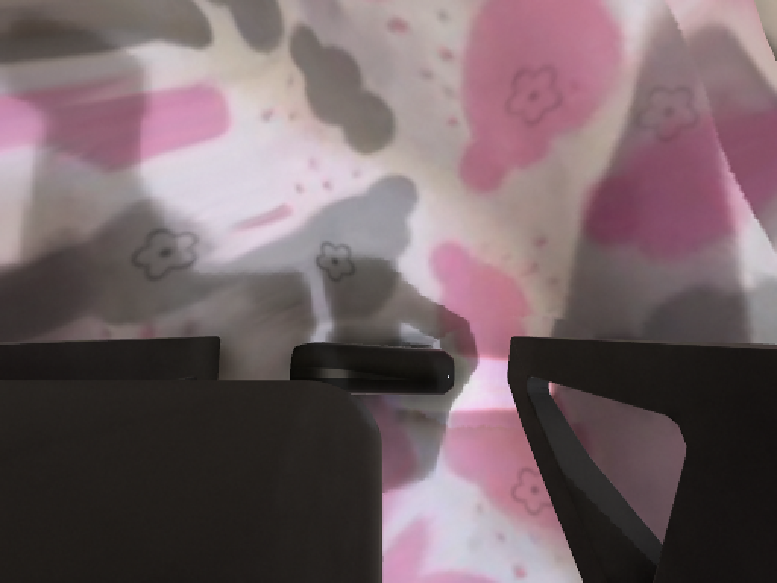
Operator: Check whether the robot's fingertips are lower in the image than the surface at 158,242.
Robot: Yes
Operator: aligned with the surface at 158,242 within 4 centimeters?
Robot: No
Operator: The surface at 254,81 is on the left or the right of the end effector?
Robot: Left
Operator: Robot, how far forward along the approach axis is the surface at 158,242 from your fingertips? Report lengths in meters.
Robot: 0.010 meters
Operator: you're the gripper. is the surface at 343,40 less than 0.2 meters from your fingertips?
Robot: Yes
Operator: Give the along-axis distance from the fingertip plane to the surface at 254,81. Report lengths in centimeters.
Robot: 5.0 centimeters
